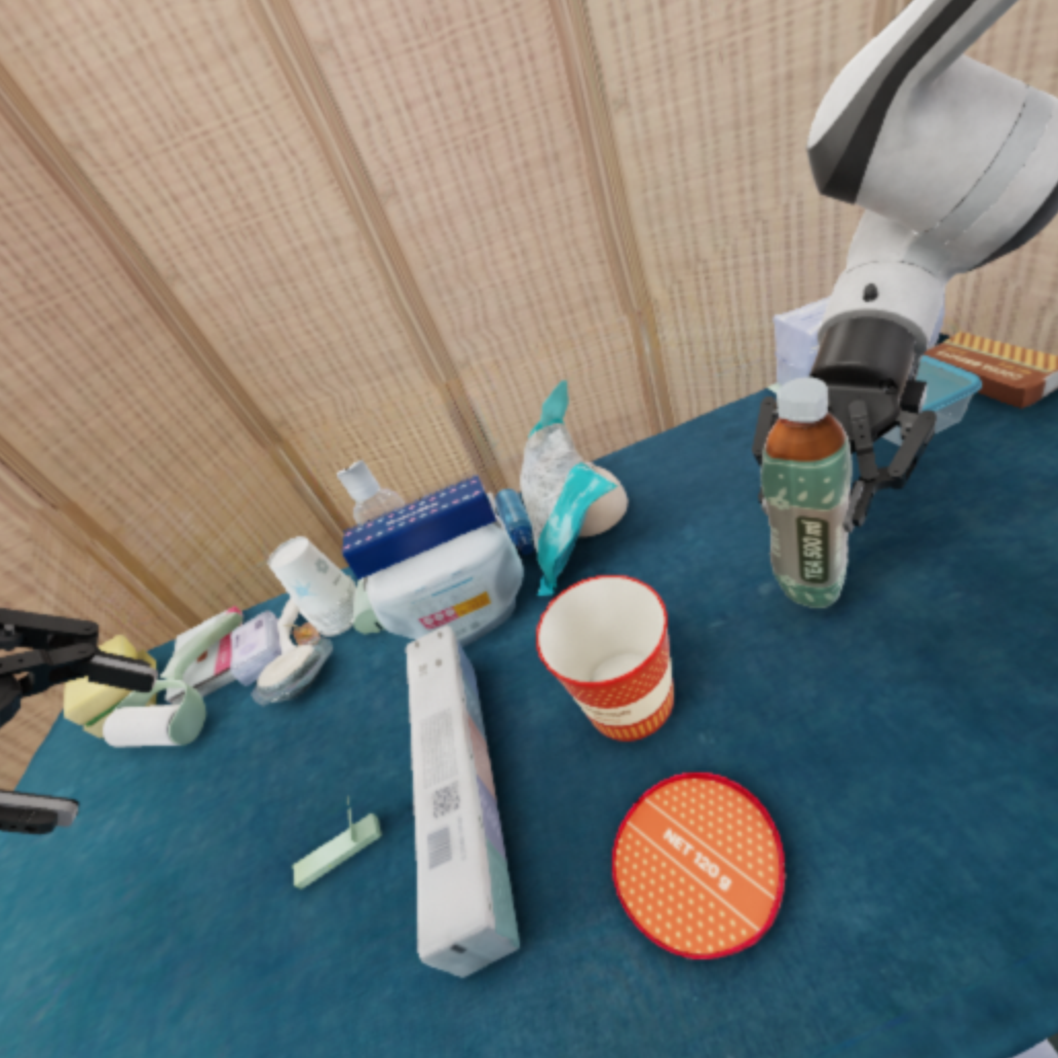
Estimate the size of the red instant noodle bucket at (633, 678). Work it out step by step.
True span ≈ 14.2 cm
Opposite edges: (567, 587), (669, 712)
Span in pixels = √((669 − 567)² + (712 − 587)²) = 161 px
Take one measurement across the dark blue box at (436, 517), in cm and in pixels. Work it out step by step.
True span ≈ 15.8 cm
Opposite edges: (345, 557), (488, 495)
Span in pixels = √((488 − 345)² + (557 − 495)²) = 156 px
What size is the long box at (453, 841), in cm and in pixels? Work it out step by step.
True span ≈ 26.8 cm
Opposite edges: (424, 636), (472, 971)
Span in pixels = √((472 − 424)² + (971 − 636)²) = 338 px
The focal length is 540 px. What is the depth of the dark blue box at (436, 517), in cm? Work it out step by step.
Distance from the camera = focal length × true span ÷ span in pixels = 540 × 15.8 ÷ 156 = 54.7 cm
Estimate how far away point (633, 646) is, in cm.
52.6
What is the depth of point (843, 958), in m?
0.33
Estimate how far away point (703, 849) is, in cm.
39.0
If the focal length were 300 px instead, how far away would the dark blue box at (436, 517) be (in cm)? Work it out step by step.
Distance from the camera = focal length × true span ÷ span in pixels = 300 × 15.8 ÷ 156 = 30.4 cm
